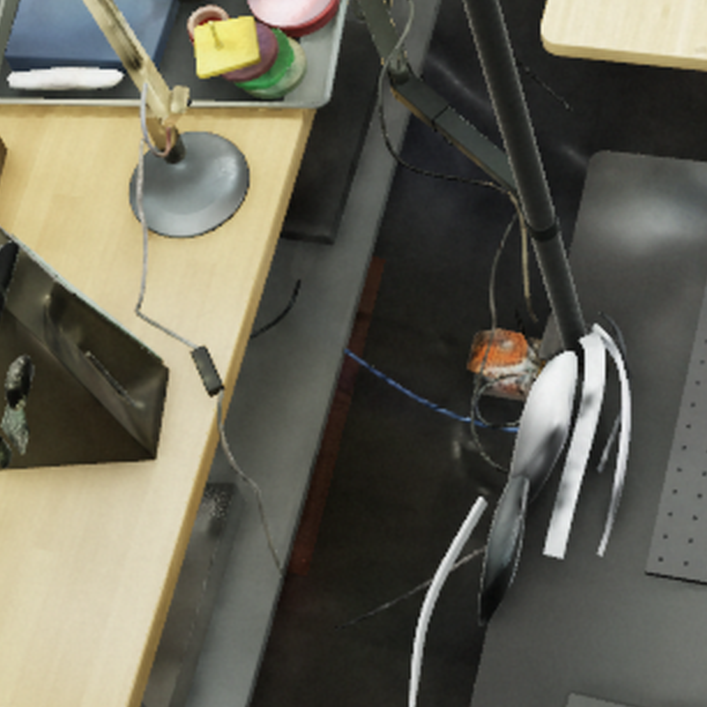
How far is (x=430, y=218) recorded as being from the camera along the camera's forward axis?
128.88 inches

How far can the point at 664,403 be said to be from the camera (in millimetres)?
2254

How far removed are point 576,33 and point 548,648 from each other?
70.8 cm

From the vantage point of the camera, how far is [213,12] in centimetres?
257.7

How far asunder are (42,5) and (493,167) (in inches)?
31.34

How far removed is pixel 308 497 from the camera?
309.1 centimetres

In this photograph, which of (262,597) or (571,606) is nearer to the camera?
(571,606)

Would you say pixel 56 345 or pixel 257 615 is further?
pixel 257 615

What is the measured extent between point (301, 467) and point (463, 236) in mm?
474

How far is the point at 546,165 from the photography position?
3.280 m

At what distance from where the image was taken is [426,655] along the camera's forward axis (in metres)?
2.949

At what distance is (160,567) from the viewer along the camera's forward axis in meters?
2.285

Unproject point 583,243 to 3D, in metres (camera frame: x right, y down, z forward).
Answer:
(0.254, -0.121, 2.365)

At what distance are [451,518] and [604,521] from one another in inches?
33.29

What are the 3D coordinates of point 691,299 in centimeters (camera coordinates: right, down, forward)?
(36.4, -5.9, 230.7)

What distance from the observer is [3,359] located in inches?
88.53
